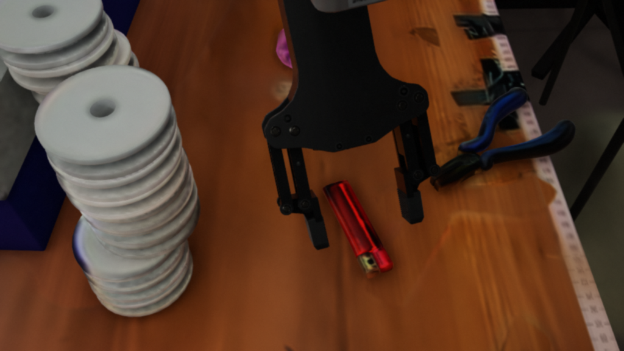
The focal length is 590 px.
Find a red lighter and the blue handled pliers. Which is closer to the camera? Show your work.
Red lighter: pixel (371, 255), depth: about 40.7 cm
Blue handled pliers: pixel (450, 171), depth: about 45.2 cm
Depths: 40.7 < 45.2
Answer: red lighter
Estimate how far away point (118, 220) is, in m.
0.323
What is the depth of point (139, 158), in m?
0.297
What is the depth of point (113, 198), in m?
0.304
